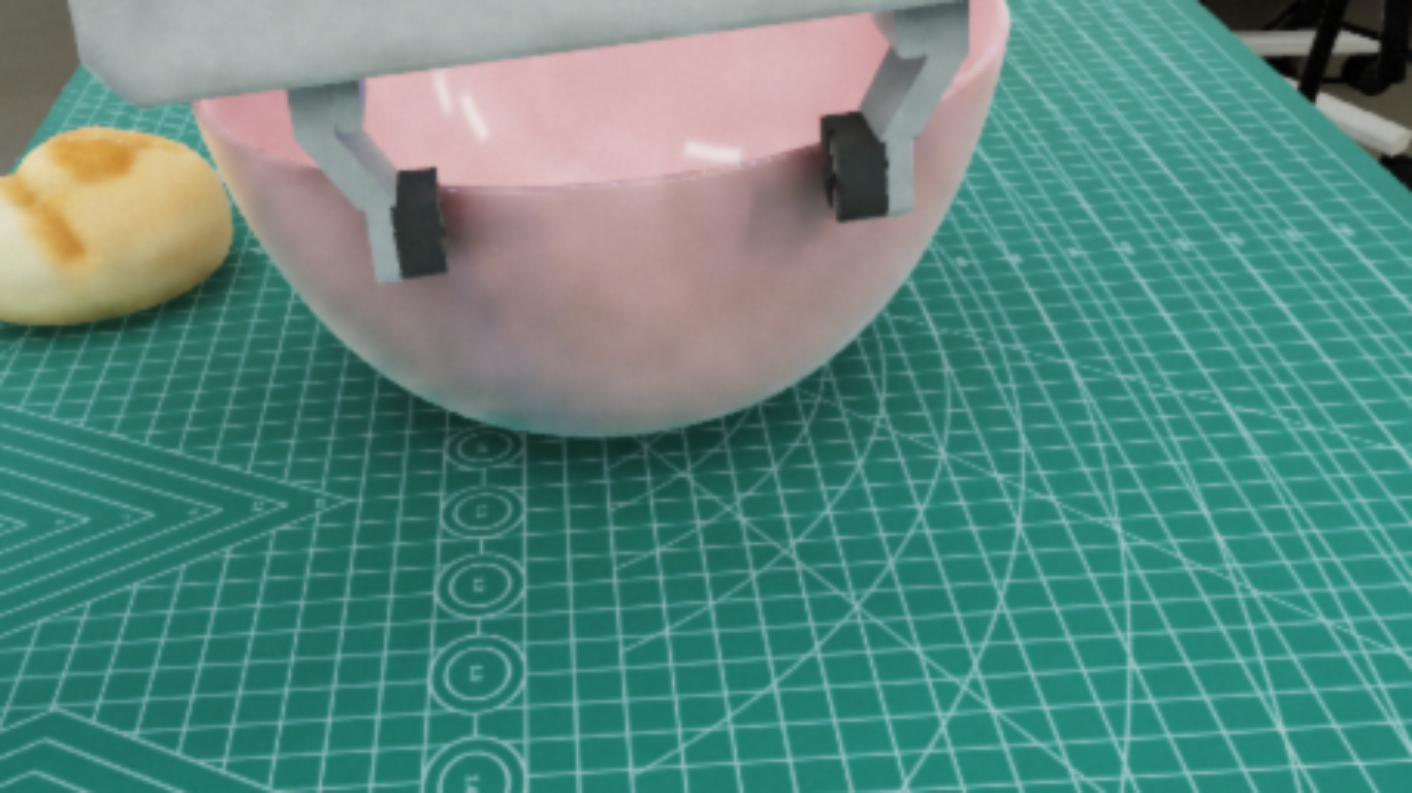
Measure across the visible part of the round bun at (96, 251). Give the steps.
True size ≈ 5.9 cm
Opposite edges: (67, 133), (113, 318)
Size in pixels = √((113 - 67)² + (318 - 133)²) = 191 px
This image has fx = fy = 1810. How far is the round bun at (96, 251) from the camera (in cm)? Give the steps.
Depth = focal length · true size / size in pixels = 1810 · 5.9 / 191 = 55.9 cm
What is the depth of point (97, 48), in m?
0.33
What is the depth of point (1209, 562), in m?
0.38
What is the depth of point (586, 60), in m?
0.55
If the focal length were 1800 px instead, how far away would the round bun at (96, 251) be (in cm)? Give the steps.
Depth = focal length · true size / size in pixels = 1800 · 5.9 / 191 = 55.6 cm
